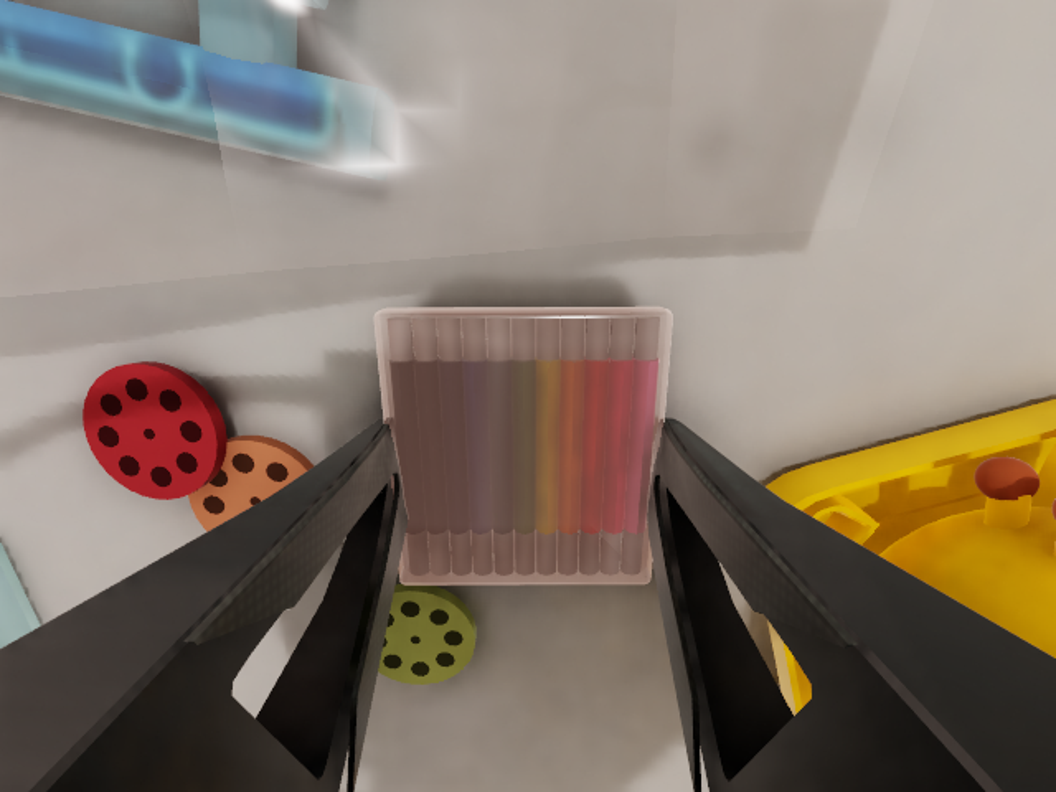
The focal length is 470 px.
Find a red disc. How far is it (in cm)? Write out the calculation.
Position in the image: (136, 428)
Edge pixels: (122, 364), (187, 494)
Apparent size = sqrt((187 - 122)^2 + (494 - 364)^2) = 145 px
Physical size: about 3.0 cm
Depth = focal length * physical size / apparent size = 470 * 3.0 / 145 = 9.7 cm
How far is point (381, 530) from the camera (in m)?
0.093
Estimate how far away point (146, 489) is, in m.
0.104
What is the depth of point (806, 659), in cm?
5.0
